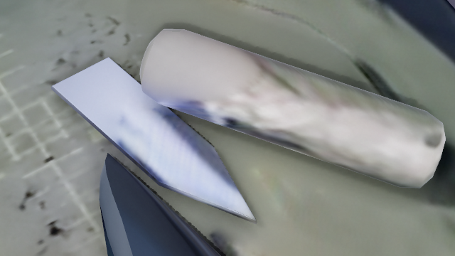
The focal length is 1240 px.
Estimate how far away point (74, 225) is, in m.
0.526
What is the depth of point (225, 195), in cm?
53.2
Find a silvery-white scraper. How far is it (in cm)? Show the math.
Location: (109, 91)
Edges: (77, 72), (252, 223)
Apparent span = sqrt((252 - 77)**2 + (223 - 72)**2) = 231 px
Actual span ~ 10.7 cm
Depth = focal length * actual span / apparent span = 1240 * 10.7 / 231 = 57.4 cm
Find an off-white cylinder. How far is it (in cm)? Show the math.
Location: (183, 84)
Edges: (142, 57), (440, 158)
Apparent span = sqrt((440 - 142)**2 + (158 - 57)**2) = 315 px
Actual span ~ 13.4 cm
Depth = focal length * actual span / apparent span = 1240 * 13.4 / 315 = 52.7 cm
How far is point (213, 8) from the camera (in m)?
0.593
